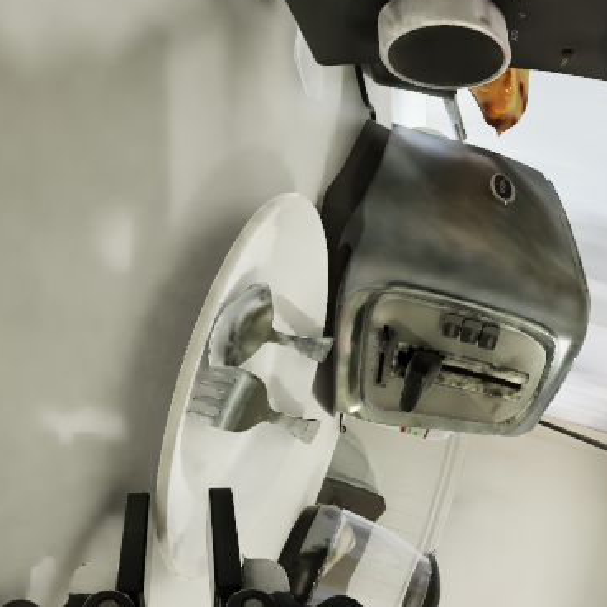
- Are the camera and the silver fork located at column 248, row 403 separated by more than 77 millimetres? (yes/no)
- Yes
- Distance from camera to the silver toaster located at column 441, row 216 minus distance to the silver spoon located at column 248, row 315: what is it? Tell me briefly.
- 104 millimetres, approximately.
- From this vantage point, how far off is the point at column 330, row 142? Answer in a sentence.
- It's about 286 millimetres away.
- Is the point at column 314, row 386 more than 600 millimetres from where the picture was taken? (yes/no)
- No
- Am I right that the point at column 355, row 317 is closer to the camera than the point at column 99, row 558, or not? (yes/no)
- No
